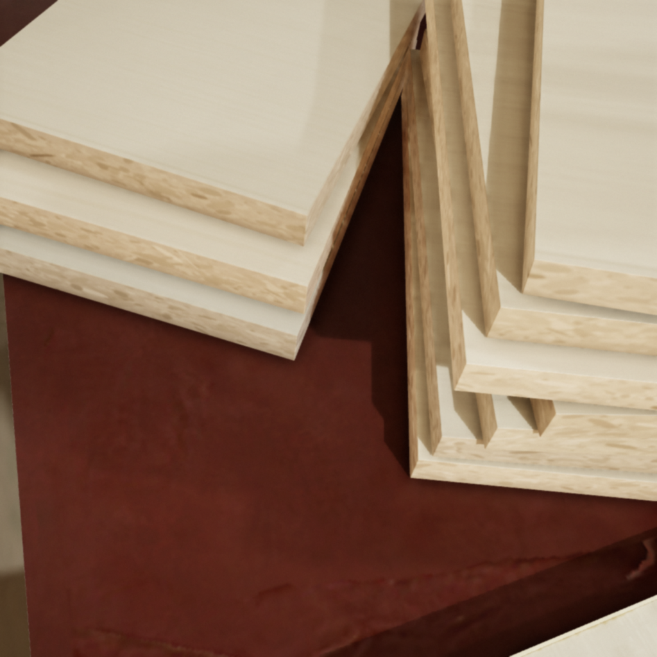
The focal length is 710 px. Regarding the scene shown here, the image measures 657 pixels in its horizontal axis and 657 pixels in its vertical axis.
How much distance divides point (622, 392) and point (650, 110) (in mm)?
111

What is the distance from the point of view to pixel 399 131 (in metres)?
0.452

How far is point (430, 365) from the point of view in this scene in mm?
308

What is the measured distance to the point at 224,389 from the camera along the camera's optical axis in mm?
320

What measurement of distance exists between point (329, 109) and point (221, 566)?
0.223 meters

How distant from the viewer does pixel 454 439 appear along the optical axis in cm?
27.9

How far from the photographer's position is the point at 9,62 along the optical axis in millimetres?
354

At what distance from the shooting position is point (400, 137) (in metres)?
0.448

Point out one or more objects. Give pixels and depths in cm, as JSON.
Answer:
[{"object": "plank", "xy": [614, 423], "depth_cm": 25.6}]

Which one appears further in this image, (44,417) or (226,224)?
(226,224)

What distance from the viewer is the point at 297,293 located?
1.036ft

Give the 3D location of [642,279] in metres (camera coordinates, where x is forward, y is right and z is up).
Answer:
(0.220, 0.097, 0.015)

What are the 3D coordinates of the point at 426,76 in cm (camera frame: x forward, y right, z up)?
(42.1, 5.8, 14.9)

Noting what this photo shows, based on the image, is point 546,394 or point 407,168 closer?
point 546,394

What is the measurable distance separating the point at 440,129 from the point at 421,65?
0.130 meters

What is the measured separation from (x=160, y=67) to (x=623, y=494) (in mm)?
301

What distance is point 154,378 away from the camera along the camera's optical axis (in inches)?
12.59

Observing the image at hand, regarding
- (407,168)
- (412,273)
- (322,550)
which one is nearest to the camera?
(322,550)
